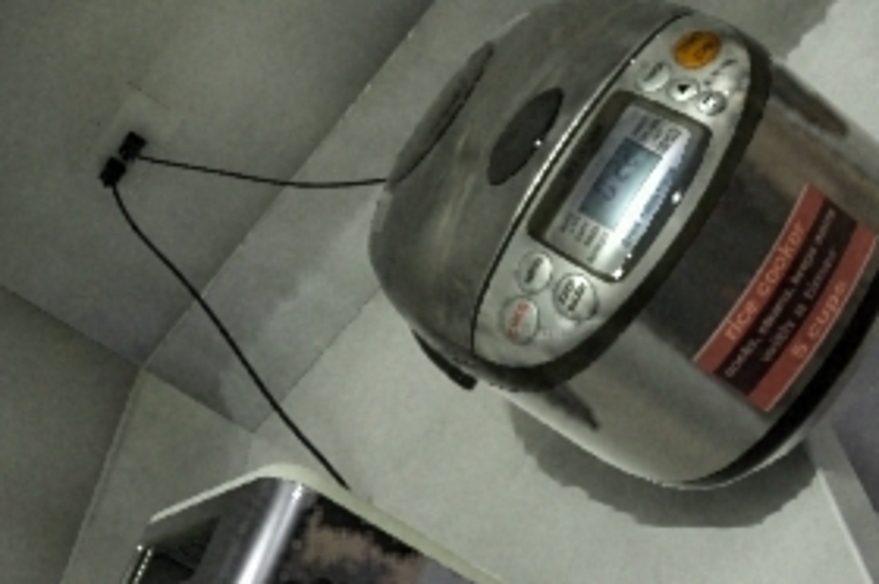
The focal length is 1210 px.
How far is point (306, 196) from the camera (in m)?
1.314
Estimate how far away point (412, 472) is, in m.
0.994
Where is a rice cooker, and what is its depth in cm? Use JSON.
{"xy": [616, 299], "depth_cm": 54.1}
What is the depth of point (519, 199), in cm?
58.5
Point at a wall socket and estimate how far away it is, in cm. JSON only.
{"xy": [111, 130], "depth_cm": 129.7}
